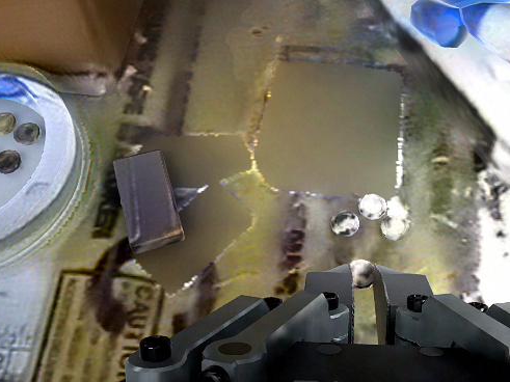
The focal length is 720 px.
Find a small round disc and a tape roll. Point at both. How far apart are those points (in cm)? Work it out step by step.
Small round disc: at (27, 136), depth ~ 28.4 cm
Tape roll: at (22, 210), depth ~ 25.0 cm
Offset across the image ~ 3.1 cm
Depth offset = 28.4 - 25.0 = 3.4 cm
Distance = sqrt(offset across the image**2 + depth offset**2) = sqrt(3.1**2 + 3.4**2) = 4.6 cm
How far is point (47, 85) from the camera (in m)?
0.276
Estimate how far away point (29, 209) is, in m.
0.251
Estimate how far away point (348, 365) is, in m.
0.133
